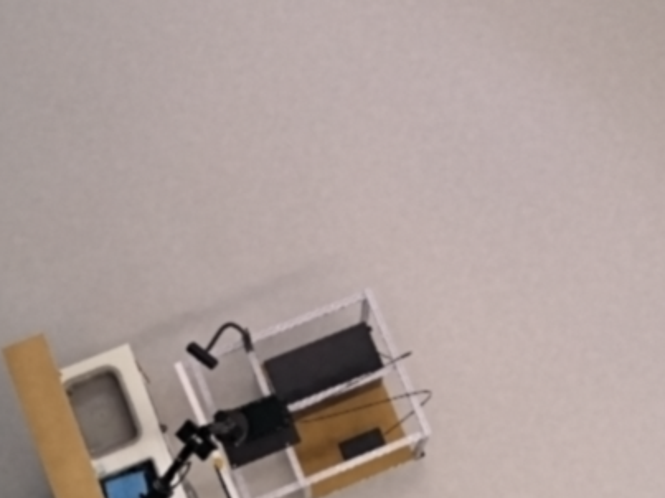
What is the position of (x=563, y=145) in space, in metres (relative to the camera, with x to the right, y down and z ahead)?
(0.784, -0.350, 4.940)

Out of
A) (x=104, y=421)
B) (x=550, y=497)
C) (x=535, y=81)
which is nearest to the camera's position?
(x=104, y=421)

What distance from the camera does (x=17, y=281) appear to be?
4.800 meters

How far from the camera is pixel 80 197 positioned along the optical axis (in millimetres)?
4879

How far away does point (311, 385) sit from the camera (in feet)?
14.200

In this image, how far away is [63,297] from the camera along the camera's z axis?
4786 millimetres

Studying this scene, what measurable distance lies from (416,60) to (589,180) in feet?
2.373

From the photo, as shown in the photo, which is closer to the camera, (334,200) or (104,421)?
(104,421)

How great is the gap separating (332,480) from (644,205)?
140.7 centimetres

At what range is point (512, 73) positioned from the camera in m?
5.010

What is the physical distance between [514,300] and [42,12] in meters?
1.891

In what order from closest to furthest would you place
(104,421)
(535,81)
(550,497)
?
1. (104,421)
2. (550,497)
3. (535,81)

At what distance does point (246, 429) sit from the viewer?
4.008m

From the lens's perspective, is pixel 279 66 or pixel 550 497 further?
pixel 279 66

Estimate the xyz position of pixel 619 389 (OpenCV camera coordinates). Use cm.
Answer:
(93.5, 45.9, 471.4)

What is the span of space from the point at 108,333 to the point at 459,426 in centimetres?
117.8

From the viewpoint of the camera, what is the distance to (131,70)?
196.95 inches

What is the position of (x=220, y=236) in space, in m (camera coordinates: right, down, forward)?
(-0.371, -0.041, 4.845)

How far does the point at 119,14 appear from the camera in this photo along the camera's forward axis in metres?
5.058

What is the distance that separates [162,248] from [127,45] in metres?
0.733

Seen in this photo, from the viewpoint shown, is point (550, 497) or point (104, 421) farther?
point (550, 497)

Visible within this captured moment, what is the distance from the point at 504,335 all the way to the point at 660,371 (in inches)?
20.70

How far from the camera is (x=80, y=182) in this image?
16.054 feet
